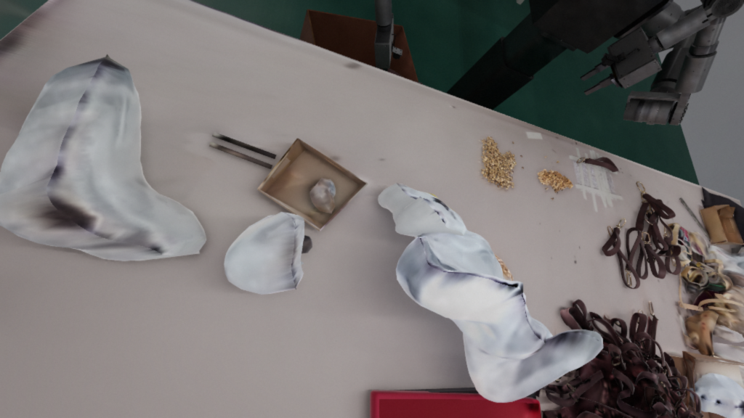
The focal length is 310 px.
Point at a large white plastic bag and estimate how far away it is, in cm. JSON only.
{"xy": [489, 304], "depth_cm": 44.4}
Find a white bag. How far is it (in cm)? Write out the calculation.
Position in the image: (92, 114)
Edge pixels: (39, 94), (117, 260)
Apparent span = √((117 − 39)² + (260 − 94)²) = 183 px
Actual span ≈ 24.6 cm
Depth = focal length × actual span ÷ apparent span = 310 × 24.6 ÷ 183 = 41.7 cm
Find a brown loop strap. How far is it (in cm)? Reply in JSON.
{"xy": [617, 231], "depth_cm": 105.0}
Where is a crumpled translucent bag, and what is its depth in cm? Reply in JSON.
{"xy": [318, 197], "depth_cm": 62.6}
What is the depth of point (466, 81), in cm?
142.3
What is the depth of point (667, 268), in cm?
111.8
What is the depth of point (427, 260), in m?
0.499
